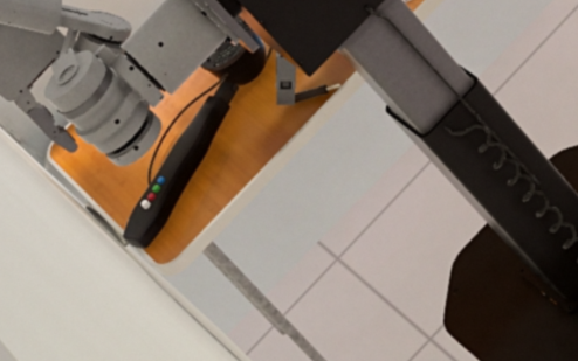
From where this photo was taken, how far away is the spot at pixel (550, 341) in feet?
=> 14.2
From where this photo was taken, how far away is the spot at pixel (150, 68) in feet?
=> 12.4
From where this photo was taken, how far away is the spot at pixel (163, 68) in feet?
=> 12.4
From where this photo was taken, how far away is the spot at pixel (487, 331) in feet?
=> 14.6
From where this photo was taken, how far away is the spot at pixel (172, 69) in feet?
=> 12.4
